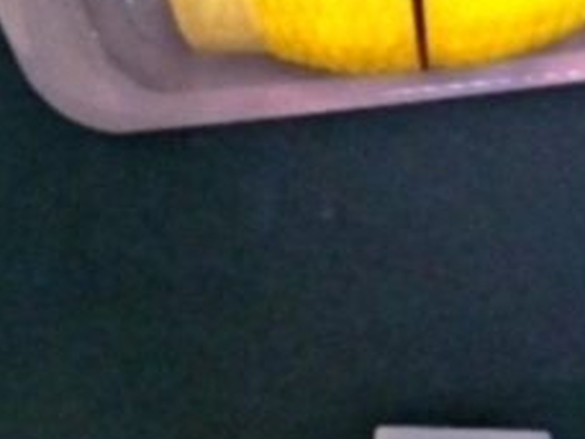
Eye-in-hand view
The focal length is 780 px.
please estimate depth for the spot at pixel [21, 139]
The camera is 18.2 cm from the spot at pixel [21, 139].
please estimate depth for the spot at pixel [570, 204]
The camera is 16.4 cm from the spot at pixel [570, 204].
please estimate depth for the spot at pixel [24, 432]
The camera is 21.4 cm from the spot at pixel [24, 432].
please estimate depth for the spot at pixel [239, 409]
The camera is 20.0 cm from the spot at pixel [239, 409].
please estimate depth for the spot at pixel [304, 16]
The camera is 12.4 cm from the spot at pixel [304, 16].
